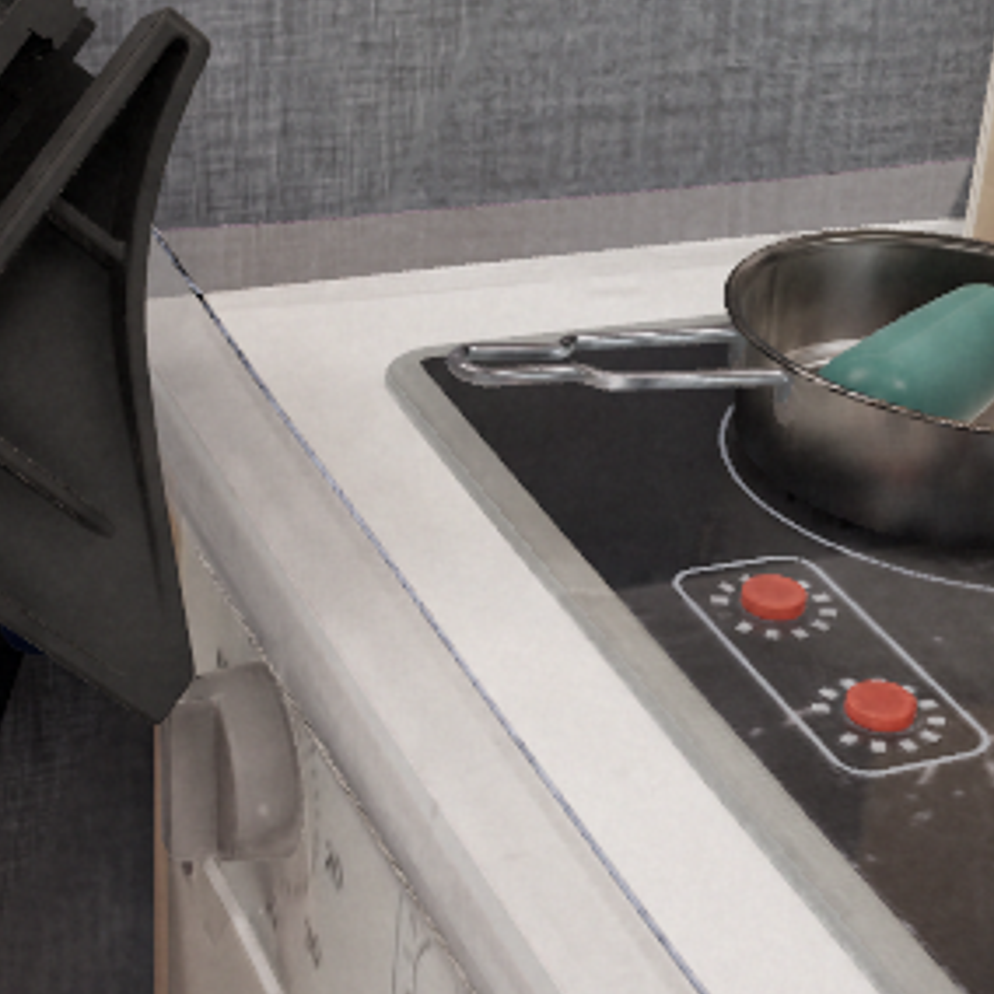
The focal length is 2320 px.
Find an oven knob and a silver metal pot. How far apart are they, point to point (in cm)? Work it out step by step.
Oven knob: at (260, 817), depth ≈ 45.9 cm
Silver metal pot: at (873, 467), depth ≈ 43.5 cm
Gap across the image ≈ 13.6 cm
Depth gap = 45.9 − 43.5 = 2.4 cm
Distance = √(gap across the image² + depth gap²) = √(13.6² + 2.4²) = 13.8 cm
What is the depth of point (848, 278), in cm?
50.3
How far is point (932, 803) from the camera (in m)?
0.37
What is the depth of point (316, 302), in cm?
53.6
